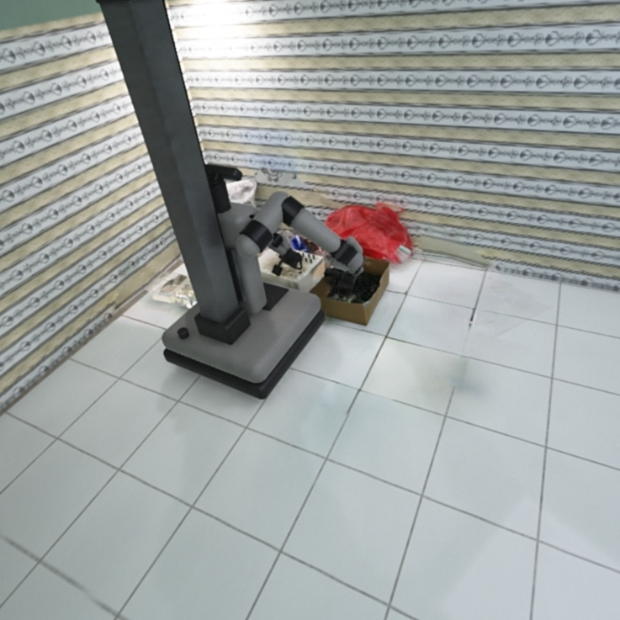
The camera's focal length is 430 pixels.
What is the depth value of the spot at pixel x=314, y=18? Use a full sentence. Measured from the camera, the spot at pixel x=314, y=18 is 5.8 ft away.
Could you tell me how far apart the spot at pixel x=314, y=18 and the spot at pixel x=392, y=34 really are? Use a full sentence. Taking depth into account, the spot at pixel x=314, y=18 and the spot at pixel x=392, y=34 are 1.1 ft apart.
closer one? the spot at pixel x=506, y=610 / the spot at pixel x=177, y=235
Use a full sentence. From the camera's viewpoint, the closer of the spot at pixel x=506, y=610 and the spot at pixel x=177, y=235 is the spot at pixel x=506, y=610.
farther from camera: the spot at pixel x=613, y=19 or the spot at pixel x=463, y=579? Use a full sentence. Ranking the spot at pixel x=613, y=19 and the spot at pixel x=463, y=579 by depth, the farther comes out as the spot at pixel x=613, y=19.
Guess how far the spot at pixel x=276, y=296 is from the lens. Use a full sentence. The distance from the camera to the spot at pixel x=276, y=296 is 5.7 ft.
distance camera the spot at pixel x=392, y=34
Use a full sentence. The range from the camera to the spot at pixel x=392, y=34 is 5.5 ft.
Length of the straight line joining the spot at pixel x=506, y=610 and the spot at pixel x=276, y=296? Use a full sentence. Going straight from the spot at pixel x=506, y=610 to the spot at pixel x=276, y=296 covers 4.0 ft.
